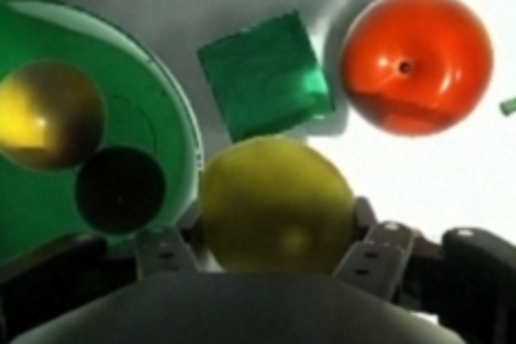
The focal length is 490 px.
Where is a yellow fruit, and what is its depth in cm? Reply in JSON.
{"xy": [61, 117], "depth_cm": 24.6}
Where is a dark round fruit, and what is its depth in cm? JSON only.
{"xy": [128, 186], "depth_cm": 25.9}
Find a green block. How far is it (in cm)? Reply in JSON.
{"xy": [246, 68], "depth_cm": 24.5}
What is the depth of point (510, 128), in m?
0.298
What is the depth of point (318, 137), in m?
0.302
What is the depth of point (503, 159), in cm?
30.1
